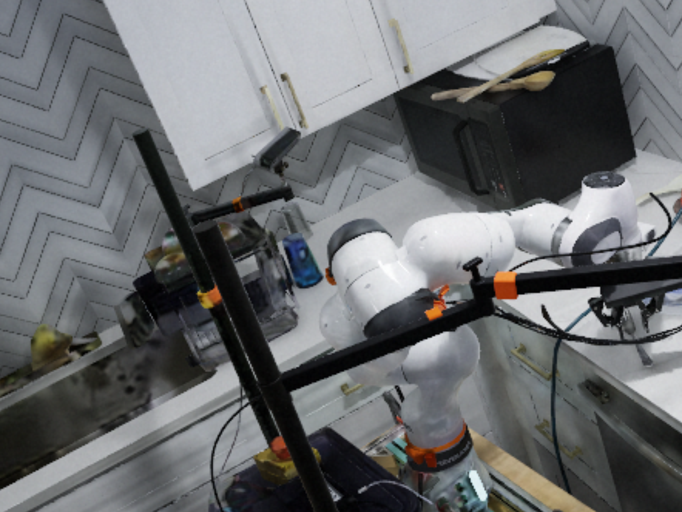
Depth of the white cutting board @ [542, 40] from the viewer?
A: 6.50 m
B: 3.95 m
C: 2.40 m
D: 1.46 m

C

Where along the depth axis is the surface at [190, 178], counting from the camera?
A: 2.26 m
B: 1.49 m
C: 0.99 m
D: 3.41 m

A

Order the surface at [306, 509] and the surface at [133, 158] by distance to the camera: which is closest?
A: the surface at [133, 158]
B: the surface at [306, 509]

B

